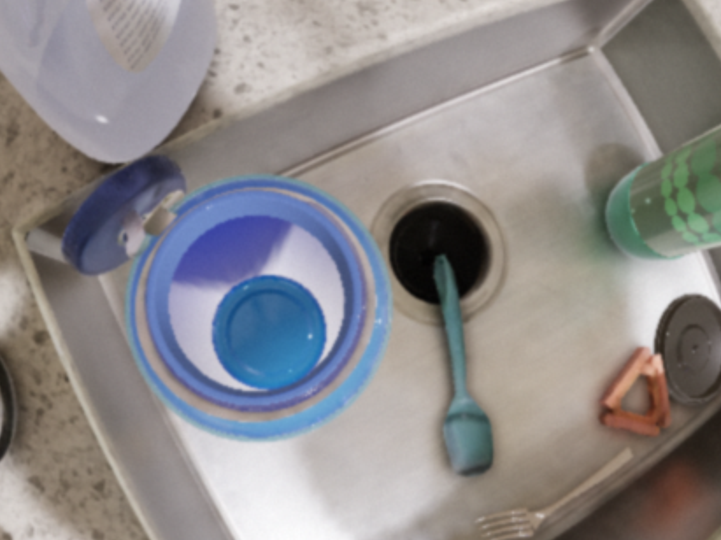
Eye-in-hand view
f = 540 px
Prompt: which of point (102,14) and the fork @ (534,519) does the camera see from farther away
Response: the fork @ (534,519)

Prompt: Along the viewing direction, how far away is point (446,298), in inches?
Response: around 17.0 in

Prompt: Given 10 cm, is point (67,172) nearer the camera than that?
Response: no

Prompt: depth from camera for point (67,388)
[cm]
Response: around 24.5 cm

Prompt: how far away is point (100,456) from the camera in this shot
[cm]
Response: around 24.3 cm

